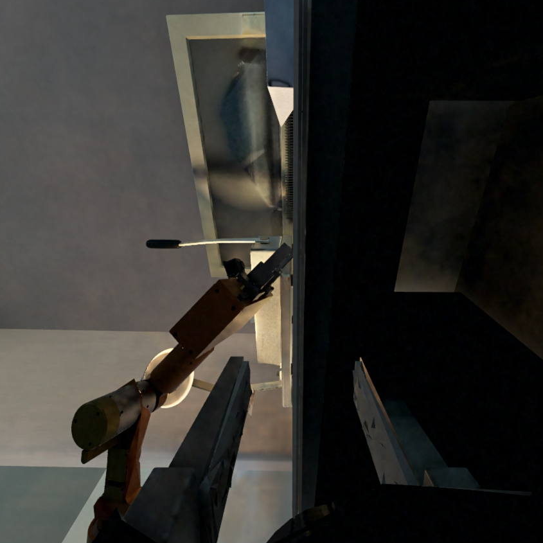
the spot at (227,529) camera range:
29.1 inches
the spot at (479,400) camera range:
23.6 inches
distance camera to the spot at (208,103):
22.4 inches
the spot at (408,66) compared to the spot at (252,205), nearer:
The spot at (408,66)
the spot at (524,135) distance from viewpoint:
27.2 inches
